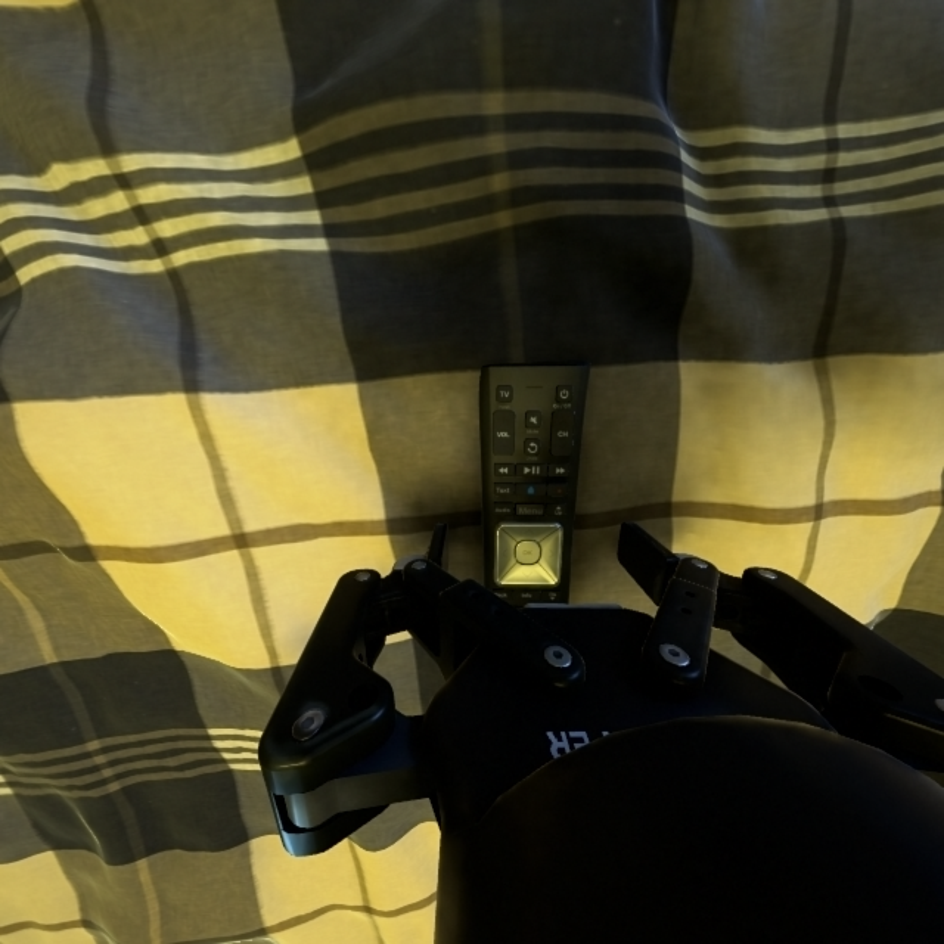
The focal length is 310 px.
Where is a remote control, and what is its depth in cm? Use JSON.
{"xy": [534, 455], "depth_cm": 14.5}
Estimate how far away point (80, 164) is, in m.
0.130
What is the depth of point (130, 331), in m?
0.141
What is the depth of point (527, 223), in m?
0.129
